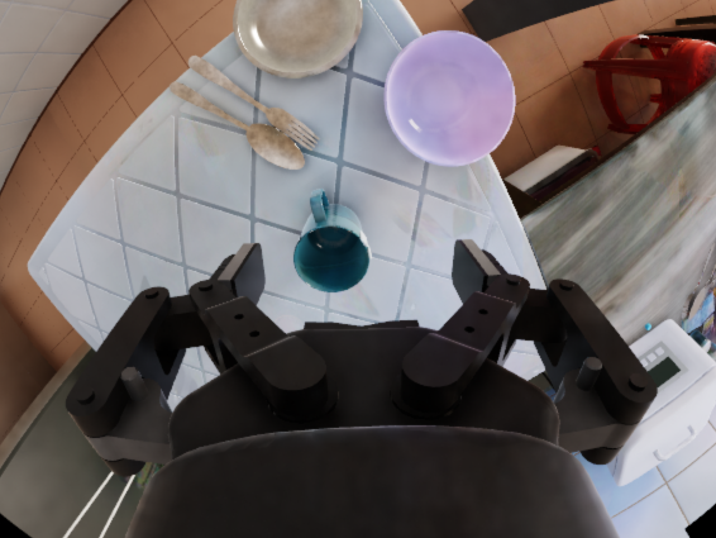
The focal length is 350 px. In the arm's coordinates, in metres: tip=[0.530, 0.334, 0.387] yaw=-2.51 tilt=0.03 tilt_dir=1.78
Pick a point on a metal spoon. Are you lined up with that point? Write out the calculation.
Metal spoon: pixel (271, 142)
Where the gripper would land: (357, 153)
Gap right in the picture ≈ -0.107 m
Gap up in the picture ≈ 0.018 m
Picture right, in the arm's axes = (cos(yaw), sin(yaw)) = (cos(-2.51), sin(-2.51)) = (-0.807, -0.590)
Picture up, in the arm's axes = (-sin(yaw), cos(yaw)) = (0.590, -0.807)
Move = gap right * picture right + gap up * picture up = -0.107 * (-0.807, -0.590) + 0.018 * (0.590, -0.807) = (0.097, 0.049) m
Goal = tip + move = (0.530, 0.334) + (0.097, 0.049) = (0.627, 0.383) m
Distance to move = sqrt(0.097^2 + 0.049^2) = 0.109 m
Lined up (within 0.02 m)? 0.109 >= 0.02, so no
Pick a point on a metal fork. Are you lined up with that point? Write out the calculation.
Metal fork: pixel (199, 65)
Where the gripper would land: (357, 153)
Gap right in the picture ≈ -0.195 m
Gap up in the picture ≈ 0.124 m
Picture right, in the arm's axes = (cos(yaw), sin(yaw)) = (cos(-2.51), sin(-2.51)) = (-0.807, -0.590)
Picture up, in the arm's axes = (-sin(yaw), cos(yaw)) = (0.590, -0.807)
Move = gap right * picture right + gap up * picture up = -0.195 * (-0.807, -0.590) + 0.124 * (0.590, -0.807) = (0.231, 0.015) m
Goal = tip + move = (0.530, 0.334) + (0.231, 0.015) = (0.761, 0.349) m
Distance to move = sqrt(0.231^2 + 0.015^2) = 0.231 m
Lined up (within 0.02 m)? 0.231 >= 0.02, so no
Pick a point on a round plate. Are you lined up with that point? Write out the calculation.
Round plate: pixel (327, 9)
Where the gripper would land: (357, 153)
Gap right in the picture ≈ -0.034 m
Gap up in the picture ≈ 0.181 m
Picture right, in the arm's axes = (cos(yaw), sin(yaw)) = (cos(-2.51), sin(-2.51)) = (-0.807, -0.590)
Picture up, in the arm's axes = (-sin(yaw), cos(yaw)) = (0.590, -0.807)
Move = gap right * picture right + gap up * picture up = -0.034 * (-0.807, -0.590) + 0.181 * (0.590, -0.807) = (0.134, -0.126) m
Goal = tip + move = (0.530, 0.334) + (0.134, -0.126) = (0.664, 0.208) m
Distance to move = sqrt(0.134^2 + (-0.126)^2) = 0.184 m
Lined up (within 0.02 m)? 0.184 >= 0.02, so no
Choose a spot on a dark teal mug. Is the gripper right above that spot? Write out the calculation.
Dark teal mug: pixel (330, 246)
Where the gripper would land: (357, 153)
Gap right in the picture ≈ -0.037 m
Gap up in the picture ≈ -0.124 m
Picture right, in the arm's axes = (cos(yaw), sin(yaw)) = (cos(-2.51), sin(-2.51)) = (-0.807, -0.590)
Picture up, in the arm's axes = (-sin(yaw), cos(yaw)) = (0.590, -0.807)
Move = gap right * picture right + gap up * picture up = -0.037 * (-0.807, -0.590) + (-0.124) * (0.590, -0.807) = (-0.043, 0.122) m
Goal = tip + move = (0.530, 0.334) + (-0.043, 0.122) = (0.487, 0.456) m
Distance to move = sqrt((-0.043)^2 + 0.122^2) = 0.129 m
Lined up (within 0.02 m)? 0.129 >= 0.02, so no
